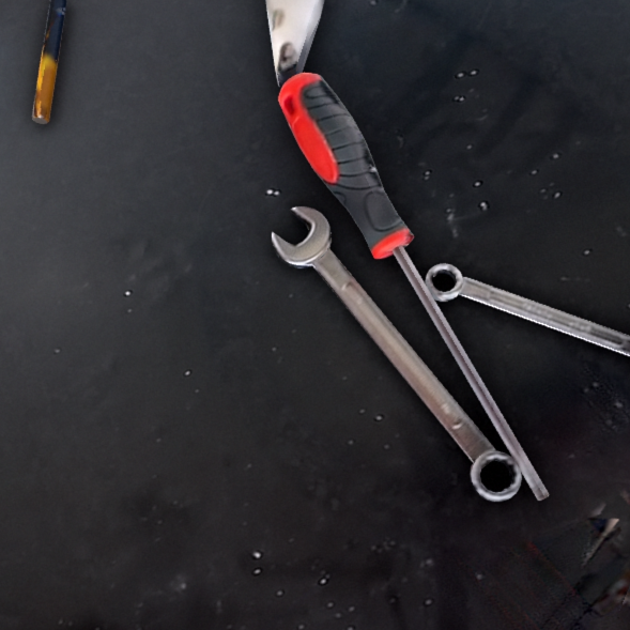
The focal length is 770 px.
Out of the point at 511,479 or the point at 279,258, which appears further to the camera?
the point at 279,258

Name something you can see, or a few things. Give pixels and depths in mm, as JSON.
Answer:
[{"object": "large silver wrench", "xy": [358, 307], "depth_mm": 410}, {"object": "small silver wrench", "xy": [548, 316], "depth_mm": 402}]

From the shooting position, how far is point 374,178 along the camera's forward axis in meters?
0.407

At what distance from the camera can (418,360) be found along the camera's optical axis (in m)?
0.401

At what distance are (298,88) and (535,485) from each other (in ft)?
0.780

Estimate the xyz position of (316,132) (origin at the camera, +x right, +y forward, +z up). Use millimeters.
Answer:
(1, 406, 96)

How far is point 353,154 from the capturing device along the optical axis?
1.324 ft

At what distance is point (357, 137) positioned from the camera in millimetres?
409

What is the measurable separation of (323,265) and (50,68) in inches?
7.86

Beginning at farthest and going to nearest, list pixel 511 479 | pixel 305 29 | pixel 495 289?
pixel 305 29, pixel 495 289, pixel 511 479

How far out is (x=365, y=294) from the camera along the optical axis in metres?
0.412

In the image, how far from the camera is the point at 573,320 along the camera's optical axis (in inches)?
15.78

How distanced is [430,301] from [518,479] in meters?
0.100

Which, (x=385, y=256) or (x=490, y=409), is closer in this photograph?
(x=490, y=409)

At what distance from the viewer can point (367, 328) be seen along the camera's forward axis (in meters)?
0.407

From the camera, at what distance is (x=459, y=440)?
39.0 cm

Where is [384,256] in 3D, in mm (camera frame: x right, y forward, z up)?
(37, 412, 31)
